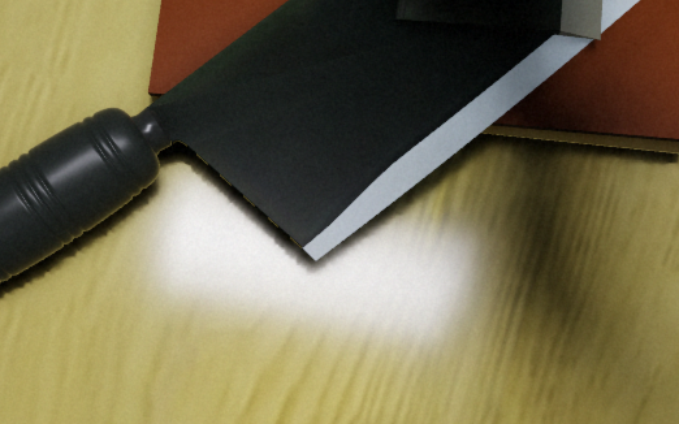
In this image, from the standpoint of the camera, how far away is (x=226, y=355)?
0.332 m

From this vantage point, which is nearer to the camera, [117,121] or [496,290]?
[117,121]

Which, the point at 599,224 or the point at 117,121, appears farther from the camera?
the point at 599,224

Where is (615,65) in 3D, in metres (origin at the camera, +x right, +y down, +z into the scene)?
(0.115, -0.061, 0.347)

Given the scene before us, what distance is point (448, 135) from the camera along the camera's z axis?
33.3 cm

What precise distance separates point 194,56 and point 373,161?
0.294 feet

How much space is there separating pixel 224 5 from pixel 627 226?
0.197m

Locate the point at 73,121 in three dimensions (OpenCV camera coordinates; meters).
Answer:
(-0.114, -0.039, 0.348)

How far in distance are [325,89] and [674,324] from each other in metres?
0.177

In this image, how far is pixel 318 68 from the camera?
33.8 cm

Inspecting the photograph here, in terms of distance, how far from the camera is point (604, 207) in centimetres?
35.7

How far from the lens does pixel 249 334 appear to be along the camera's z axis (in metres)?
0.334

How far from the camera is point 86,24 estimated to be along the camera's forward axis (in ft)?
1.172

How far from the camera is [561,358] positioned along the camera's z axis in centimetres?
34.2

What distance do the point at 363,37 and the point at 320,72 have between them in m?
0.024

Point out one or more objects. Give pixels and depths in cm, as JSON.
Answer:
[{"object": "black cleaver", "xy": [332, 92], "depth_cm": 33.5}, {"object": "reddish-brown blade guard", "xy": [612, 106], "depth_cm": 34.3}]

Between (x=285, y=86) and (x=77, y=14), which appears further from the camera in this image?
(x=77, y=14)

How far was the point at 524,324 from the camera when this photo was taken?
1.128 feet
